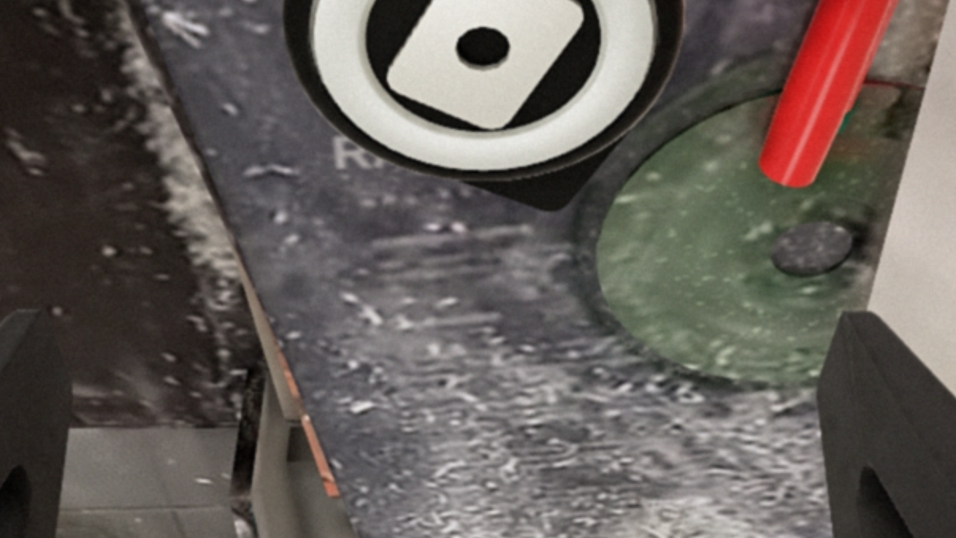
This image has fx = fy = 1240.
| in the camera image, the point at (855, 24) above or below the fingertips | above |
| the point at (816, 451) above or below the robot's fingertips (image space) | below |
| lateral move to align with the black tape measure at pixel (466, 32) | right by 3 mm |
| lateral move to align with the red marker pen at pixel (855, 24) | right by 65 mm |
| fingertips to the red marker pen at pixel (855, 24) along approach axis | 78 mm |
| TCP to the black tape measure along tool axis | 61 mm |
